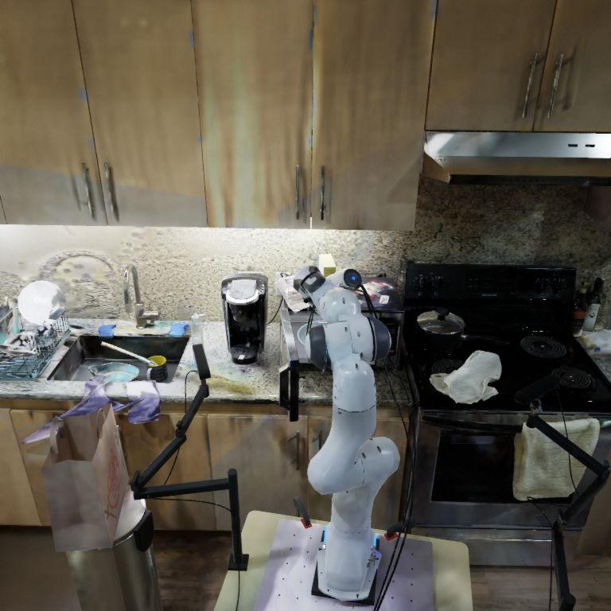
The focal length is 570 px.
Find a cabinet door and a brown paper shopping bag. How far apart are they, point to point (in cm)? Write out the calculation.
Cabinet door: at (245, 168), depth ≈ 210.0 cm
Brown paper shopping bag: at (87, 492), depth ≈ 173.1 cm
Difference across the image ≈ 116.1 cm
Depth difference = 210.0 - 173.1 = 36.9 cm
Straight-line distance = √(difference across the image² + depth difference²) = √(116.1² + 36.9²) = 121.8 cm
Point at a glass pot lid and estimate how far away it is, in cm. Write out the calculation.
Position in the image: (430, 323)
Edge pixels: (416, 321), (464, 321)
Size in the image = 464 - 416 = 48 px
Physical size ≈ 20.2 cm
Distance from the camera = focal length × physical size / size in the image = 570 × 20.2 / 48 = 239.9 cm
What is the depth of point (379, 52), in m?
1.908
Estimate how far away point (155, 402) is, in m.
2.205
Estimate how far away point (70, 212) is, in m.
2.198
